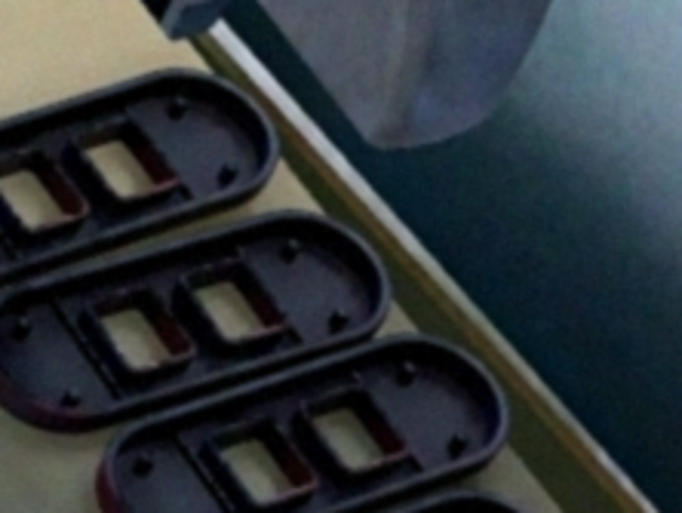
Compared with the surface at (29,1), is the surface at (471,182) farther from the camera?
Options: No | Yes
Yes
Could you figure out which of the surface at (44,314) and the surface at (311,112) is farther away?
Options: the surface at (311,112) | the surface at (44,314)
the surface at (311,112)
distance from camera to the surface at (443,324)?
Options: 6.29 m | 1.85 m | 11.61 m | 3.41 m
1.85 m
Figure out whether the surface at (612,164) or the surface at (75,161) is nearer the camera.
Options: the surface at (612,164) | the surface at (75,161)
the surface at (75,161)
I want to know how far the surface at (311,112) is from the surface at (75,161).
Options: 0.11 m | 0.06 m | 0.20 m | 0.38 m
0.38 m
